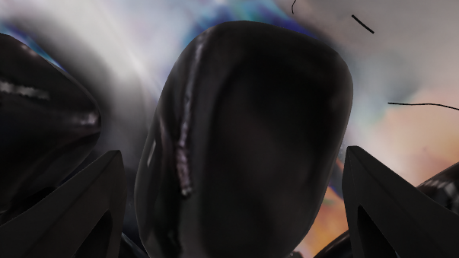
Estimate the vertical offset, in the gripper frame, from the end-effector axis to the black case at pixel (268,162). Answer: down 4 cm
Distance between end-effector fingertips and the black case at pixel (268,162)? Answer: 7 cm
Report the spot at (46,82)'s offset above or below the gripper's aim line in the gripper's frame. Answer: down 2 cm
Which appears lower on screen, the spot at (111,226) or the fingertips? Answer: the spot at (111,226)
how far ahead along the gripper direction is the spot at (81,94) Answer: 8 cm
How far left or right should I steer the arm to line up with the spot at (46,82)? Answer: left 8 cm
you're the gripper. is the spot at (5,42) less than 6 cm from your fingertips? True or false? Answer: false
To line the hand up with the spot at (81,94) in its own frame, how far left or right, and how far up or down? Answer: left 7 cm and down 3 cm
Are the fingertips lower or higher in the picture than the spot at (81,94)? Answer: lower
